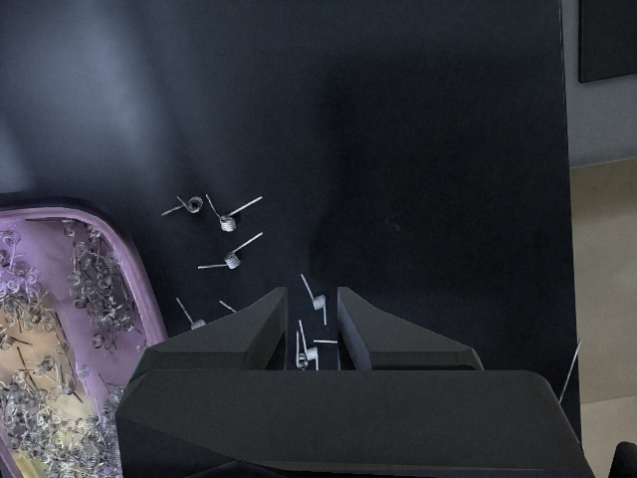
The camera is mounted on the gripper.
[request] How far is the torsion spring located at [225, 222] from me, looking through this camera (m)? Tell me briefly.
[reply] The torsion spring located at [225, 222] has a depth from the camera of 0.187 metres.
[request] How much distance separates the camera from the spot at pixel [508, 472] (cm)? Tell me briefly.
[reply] The camera is separated from the spot at pixel [508, 472] by 8.4 centimetres.
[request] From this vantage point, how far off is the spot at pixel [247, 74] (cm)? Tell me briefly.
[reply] Seen from the camera, the spot at pixel [247, 74] lies at a depth of 17.2 centimetres.
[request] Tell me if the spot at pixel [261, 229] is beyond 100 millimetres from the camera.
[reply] yes
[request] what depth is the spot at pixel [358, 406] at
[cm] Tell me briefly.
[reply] In camera coordinates, the spot at pixel [358, 406] has a depth of 9.9 centimetres.
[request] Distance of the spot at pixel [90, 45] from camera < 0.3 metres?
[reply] yes
